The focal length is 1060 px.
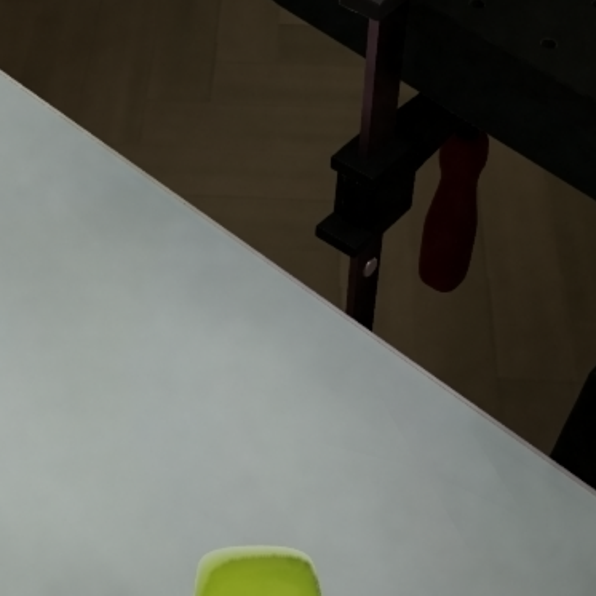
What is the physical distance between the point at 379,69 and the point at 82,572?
0.201 m

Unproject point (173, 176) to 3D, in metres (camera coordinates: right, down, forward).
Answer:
(-0.168, -0.163, 1.430)

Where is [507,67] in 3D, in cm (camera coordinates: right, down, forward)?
(7.0, -7.7, 36.6)

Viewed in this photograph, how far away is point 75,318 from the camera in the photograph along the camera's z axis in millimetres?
362

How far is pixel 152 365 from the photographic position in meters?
0.351

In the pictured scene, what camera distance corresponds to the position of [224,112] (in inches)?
59.66

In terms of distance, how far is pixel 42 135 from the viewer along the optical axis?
41.9 cm

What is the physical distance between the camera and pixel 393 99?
40.2 centimetres

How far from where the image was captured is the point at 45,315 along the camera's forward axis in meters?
0.362

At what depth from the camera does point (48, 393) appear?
342 mm

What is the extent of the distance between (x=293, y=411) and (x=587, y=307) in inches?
40.92

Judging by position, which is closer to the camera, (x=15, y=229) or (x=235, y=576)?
(x=235, y=576)

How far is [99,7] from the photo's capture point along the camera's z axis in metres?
1.656

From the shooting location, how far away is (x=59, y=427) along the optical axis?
334 millimetres

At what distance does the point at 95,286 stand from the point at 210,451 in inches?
3.12

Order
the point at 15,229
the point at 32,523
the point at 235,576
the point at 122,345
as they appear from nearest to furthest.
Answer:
the point at 235,576 < the point at 32,523 < the point at 122,345 < the point at 15,229

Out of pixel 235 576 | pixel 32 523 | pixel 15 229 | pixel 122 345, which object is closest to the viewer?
pixel 235 576

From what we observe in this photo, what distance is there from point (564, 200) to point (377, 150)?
1073 mm

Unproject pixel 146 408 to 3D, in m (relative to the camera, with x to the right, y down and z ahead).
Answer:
(-0.049, 0.036, 0.340)

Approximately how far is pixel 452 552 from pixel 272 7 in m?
1.459

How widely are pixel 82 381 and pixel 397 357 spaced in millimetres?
106

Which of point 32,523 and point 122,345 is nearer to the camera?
point 32,523
